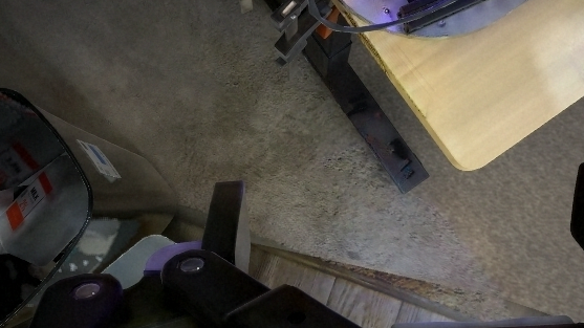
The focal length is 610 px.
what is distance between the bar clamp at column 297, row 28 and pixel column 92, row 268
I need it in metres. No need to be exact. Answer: 0.57 metres
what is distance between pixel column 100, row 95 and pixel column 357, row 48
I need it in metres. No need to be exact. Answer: 0.61 metres
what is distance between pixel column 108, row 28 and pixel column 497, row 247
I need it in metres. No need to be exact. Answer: 1.02 metres
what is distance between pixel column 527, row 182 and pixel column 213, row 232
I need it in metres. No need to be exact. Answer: 1.34 metres
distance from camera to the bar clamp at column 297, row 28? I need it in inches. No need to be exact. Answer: 27 inches
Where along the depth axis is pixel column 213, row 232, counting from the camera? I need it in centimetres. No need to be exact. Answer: 13 centimetres
